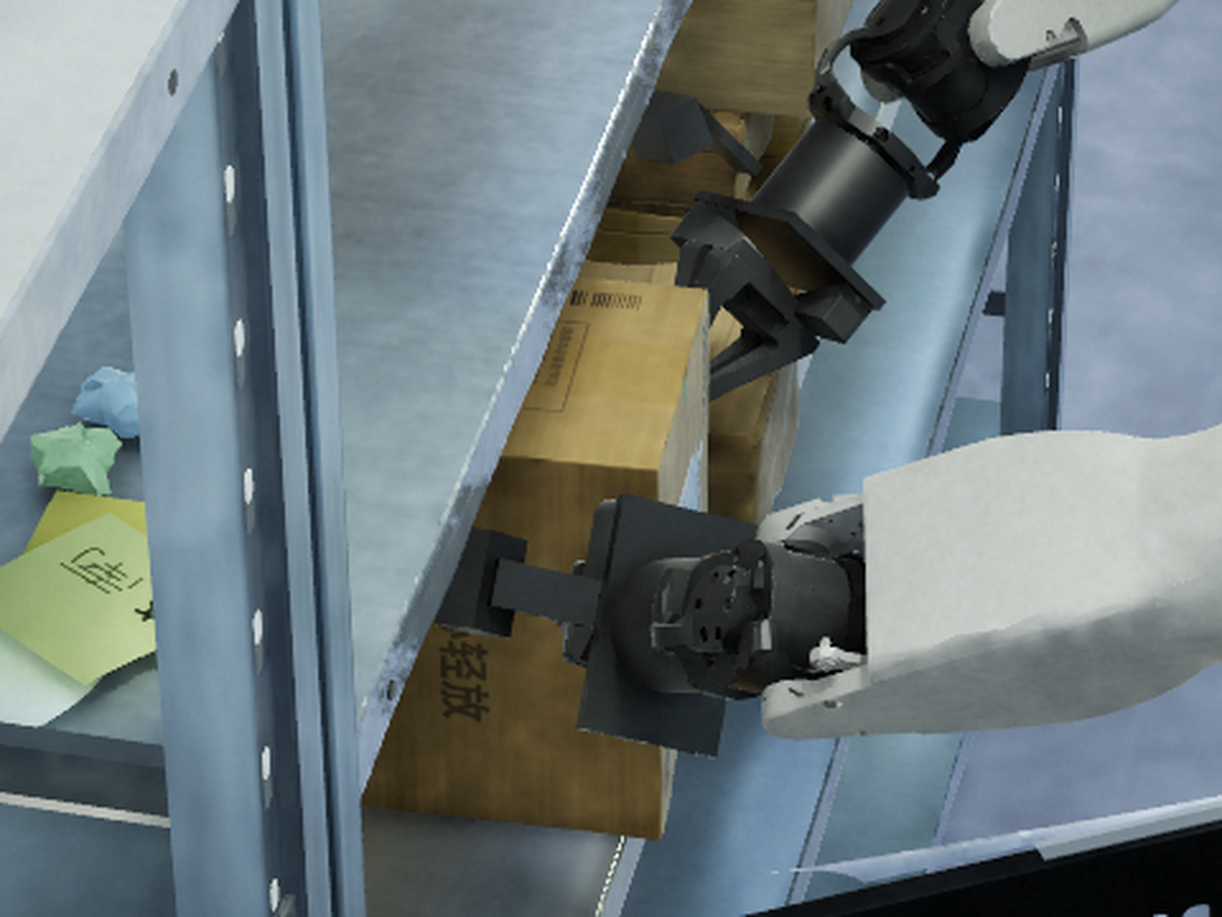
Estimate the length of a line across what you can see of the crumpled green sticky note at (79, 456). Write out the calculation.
True size ≈ 3.2 cm
Edges: (31, 447), (114, 463)
Size in pixels = √((114 − 31)² + (463 − 447)²) = 85 px
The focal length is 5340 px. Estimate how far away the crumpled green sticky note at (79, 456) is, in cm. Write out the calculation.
Depth = focal length × true size / size in pixels = 5340 × 3.2 / 85 = 201.0 cm
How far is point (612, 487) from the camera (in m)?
2.360
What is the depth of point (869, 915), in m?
2.222
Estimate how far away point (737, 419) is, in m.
2.585
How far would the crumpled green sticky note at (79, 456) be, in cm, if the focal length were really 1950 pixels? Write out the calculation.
Depth = focal length × true size / size in pixels = 1950 × 3.2 / 85 = 73.4 cm
